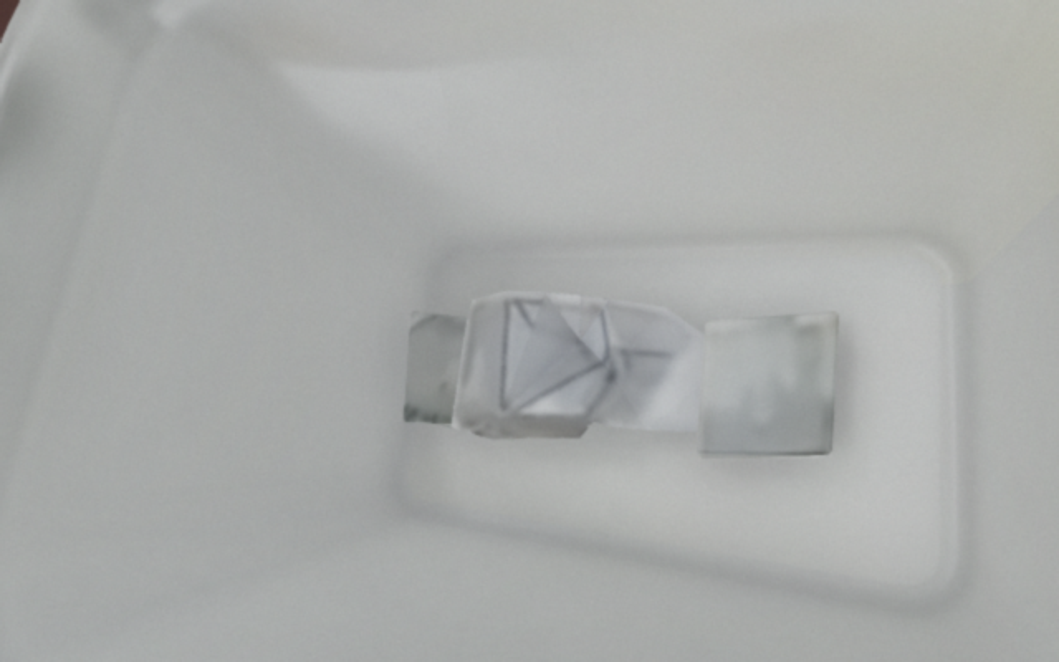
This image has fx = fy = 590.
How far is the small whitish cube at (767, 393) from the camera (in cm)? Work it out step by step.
Physical size: about 2.2 cm
Opposite edges: (767, 316), (767, 458)
Apparent size = 458 - 316 = 142 px
Distance = focal length * physical size / apparent size = 590 * 2.2 / 142 = 9.1 cm
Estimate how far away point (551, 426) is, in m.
0.099
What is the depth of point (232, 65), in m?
0.085
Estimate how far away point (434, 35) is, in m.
0.078
